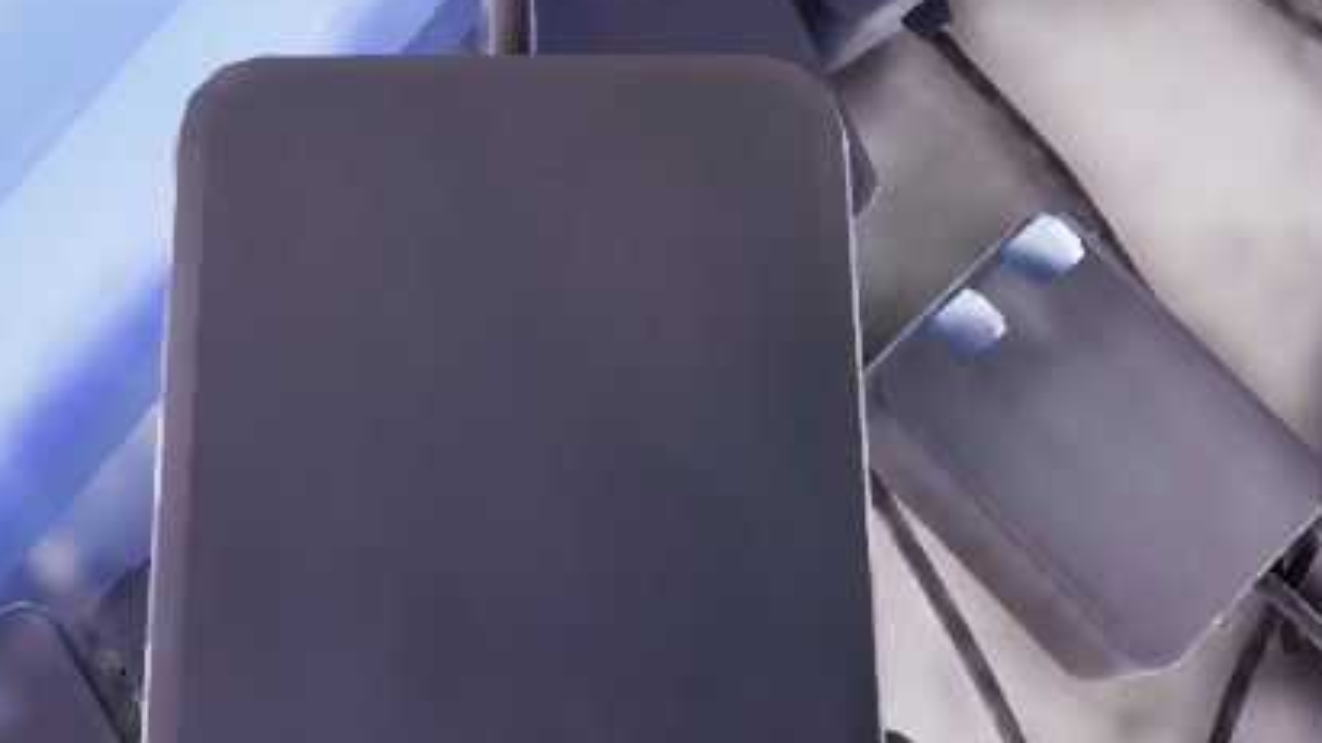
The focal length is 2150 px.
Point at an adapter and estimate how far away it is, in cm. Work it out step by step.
Pixel: (506, 342)
Opposite edges: (199, 83), (829, 92)
Size in the image = sqrt((829 - 199)^2 + (92 - 83)^2) = 630 px
Physical size: about 3.1 cm
Distance from the camera = focal length * physical size / size in the image = 2150 * 3.1 / 630 = 10.6 cm
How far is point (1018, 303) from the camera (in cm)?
25.1
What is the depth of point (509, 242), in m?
0.10
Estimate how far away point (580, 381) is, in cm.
10.1
